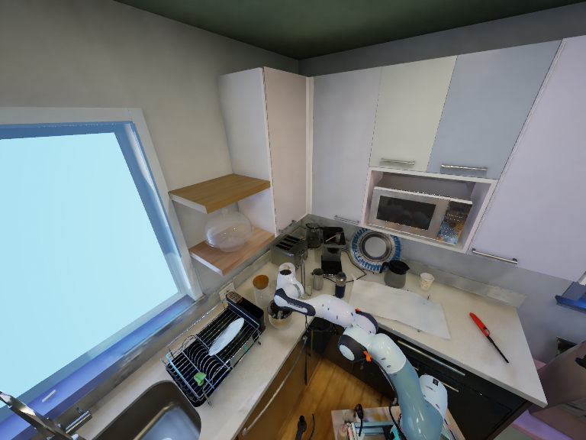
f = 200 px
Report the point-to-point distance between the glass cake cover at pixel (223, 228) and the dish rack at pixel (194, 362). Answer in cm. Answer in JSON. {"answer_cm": 73.8}
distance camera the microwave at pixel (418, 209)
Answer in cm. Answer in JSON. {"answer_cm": 116.1}
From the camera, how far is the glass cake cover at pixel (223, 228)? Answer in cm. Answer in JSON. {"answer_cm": 102.4}
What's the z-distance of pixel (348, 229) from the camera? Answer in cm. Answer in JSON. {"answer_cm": 190.9}
